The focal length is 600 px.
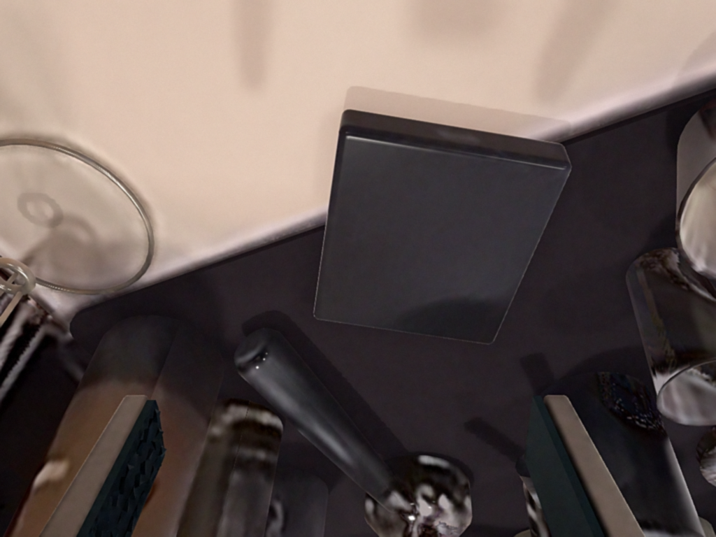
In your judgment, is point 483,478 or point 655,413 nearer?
point 655,413

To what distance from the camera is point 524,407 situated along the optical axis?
0.344 m

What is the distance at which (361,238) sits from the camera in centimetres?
24.6

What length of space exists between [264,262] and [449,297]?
0.088m

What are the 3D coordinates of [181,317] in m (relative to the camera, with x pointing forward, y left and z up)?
(0.311, 0.092, -0.025)

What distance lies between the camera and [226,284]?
0.293 metres

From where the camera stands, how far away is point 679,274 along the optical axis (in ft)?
0.808

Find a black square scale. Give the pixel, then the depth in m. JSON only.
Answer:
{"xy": [438, 227], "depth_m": 0.240}

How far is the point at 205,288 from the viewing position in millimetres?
296

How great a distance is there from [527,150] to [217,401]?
234 millimetres

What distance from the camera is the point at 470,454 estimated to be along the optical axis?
1.246 ft

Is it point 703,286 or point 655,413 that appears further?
point 655,413

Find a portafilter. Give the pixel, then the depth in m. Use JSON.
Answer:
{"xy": [443, 488], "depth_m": 0.370}

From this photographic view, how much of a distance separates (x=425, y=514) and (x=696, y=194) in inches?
9.63

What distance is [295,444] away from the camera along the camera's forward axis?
38.5 centimetres

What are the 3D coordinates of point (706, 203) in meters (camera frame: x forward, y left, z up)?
(0.222, -0.129, 0.024)

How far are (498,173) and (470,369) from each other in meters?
0.137

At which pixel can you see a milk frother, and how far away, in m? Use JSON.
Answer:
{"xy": [30, 286], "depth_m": 0.256}

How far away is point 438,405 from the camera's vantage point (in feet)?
1.142

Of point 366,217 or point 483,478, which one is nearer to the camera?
point 366,217
